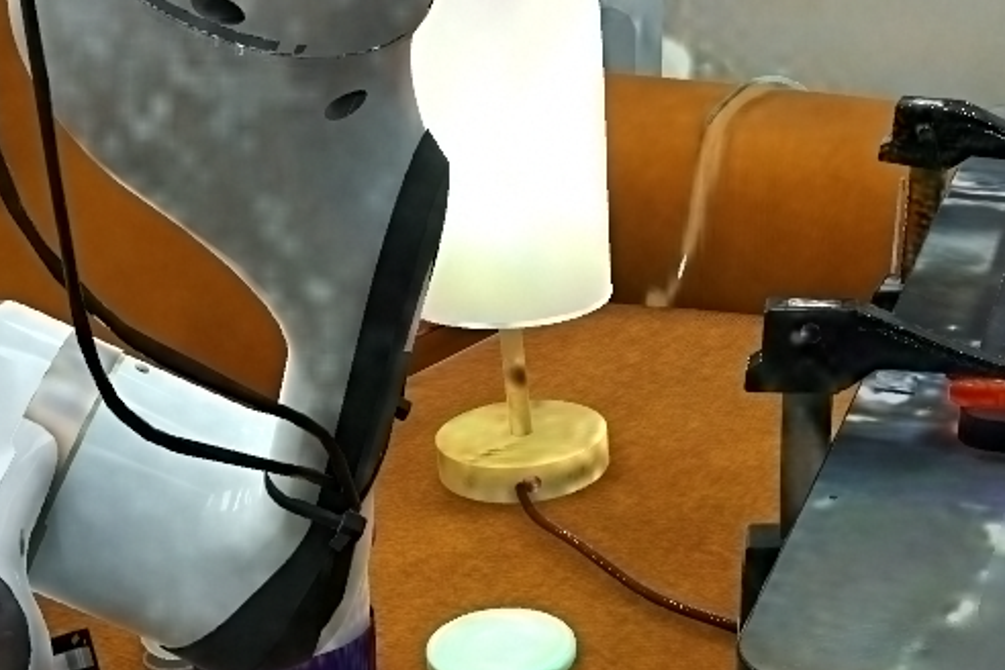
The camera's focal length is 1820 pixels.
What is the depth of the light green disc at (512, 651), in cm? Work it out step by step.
Actual span ~ 8.4 cm
Endpoints: (427, 651), (575, 651)
Span in the image = 575 - 427 = 148 px
Distance from the camera = focal length * actual span / span in the image = 1820 * 8.4 / 148 = 103.3 cm
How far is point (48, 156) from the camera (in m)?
0.44
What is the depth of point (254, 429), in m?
0.67
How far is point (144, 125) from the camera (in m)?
0.49
